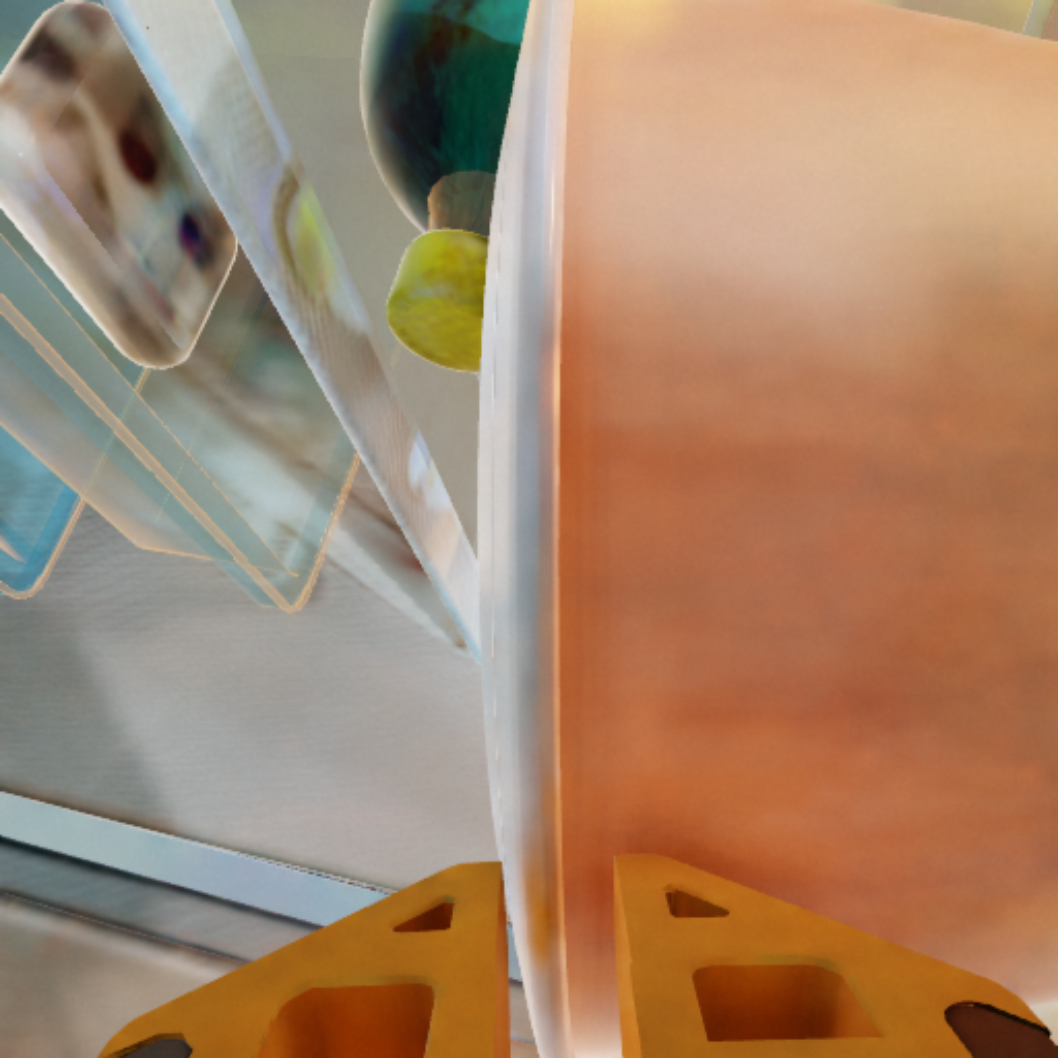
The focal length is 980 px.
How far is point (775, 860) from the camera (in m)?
0.09
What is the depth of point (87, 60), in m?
0.37
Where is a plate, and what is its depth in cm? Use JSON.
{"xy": [507, 592], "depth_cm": 8.7}
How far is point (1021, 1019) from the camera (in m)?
0.06
